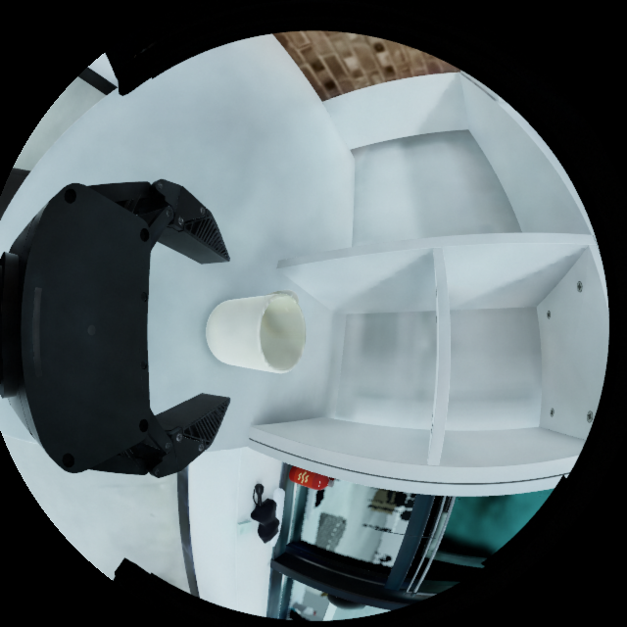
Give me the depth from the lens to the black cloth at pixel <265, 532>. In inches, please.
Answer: Maybe 25.2in.
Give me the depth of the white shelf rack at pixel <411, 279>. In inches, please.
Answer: Maybe 13.6in.
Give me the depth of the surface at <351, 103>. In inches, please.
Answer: Maybe 22.5in.
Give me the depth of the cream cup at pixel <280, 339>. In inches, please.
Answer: Maybe 11.2in.
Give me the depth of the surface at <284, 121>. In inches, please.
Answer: Maybe 15.6in.
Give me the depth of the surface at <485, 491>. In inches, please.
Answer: Maybe 5.5in.
